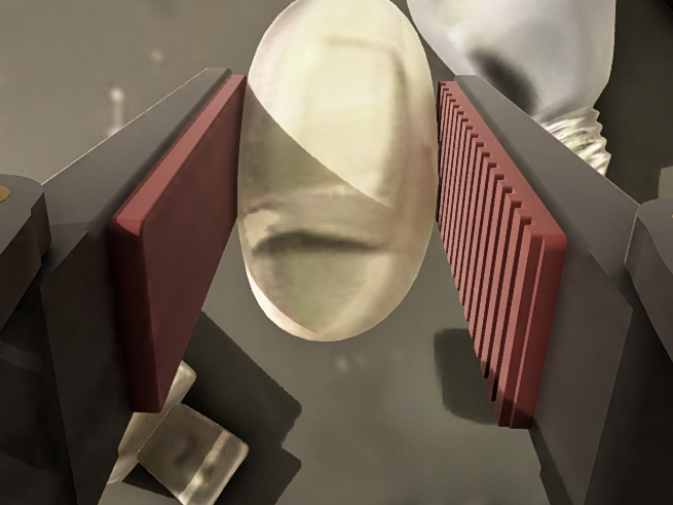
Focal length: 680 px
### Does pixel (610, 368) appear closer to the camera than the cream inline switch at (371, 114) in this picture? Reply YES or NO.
YES

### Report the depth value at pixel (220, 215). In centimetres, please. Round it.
The depth is 10 cm.

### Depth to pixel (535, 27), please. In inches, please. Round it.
Roughly 6 in.

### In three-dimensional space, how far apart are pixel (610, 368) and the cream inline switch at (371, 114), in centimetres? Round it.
Close to 7 cm.

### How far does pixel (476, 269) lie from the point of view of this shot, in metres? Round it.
Looks like 0.08 m.

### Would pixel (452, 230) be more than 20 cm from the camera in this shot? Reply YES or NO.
NO

